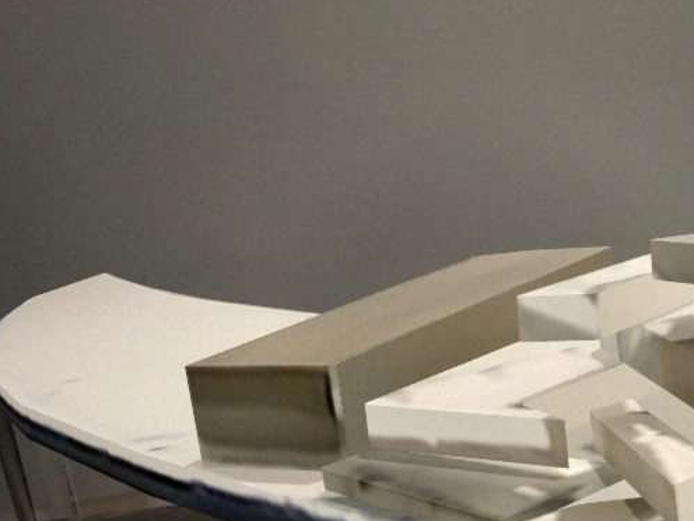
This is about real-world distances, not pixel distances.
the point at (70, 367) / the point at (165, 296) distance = 0.17 meters
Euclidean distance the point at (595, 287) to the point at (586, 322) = 0.01 meters
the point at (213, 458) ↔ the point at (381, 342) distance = 0.06 meters
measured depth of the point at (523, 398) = 0.34 meters
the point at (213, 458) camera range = 0.39 meters
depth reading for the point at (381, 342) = 0.38 meters
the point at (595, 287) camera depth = 0.33 meters
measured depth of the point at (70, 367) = 0.58 meters
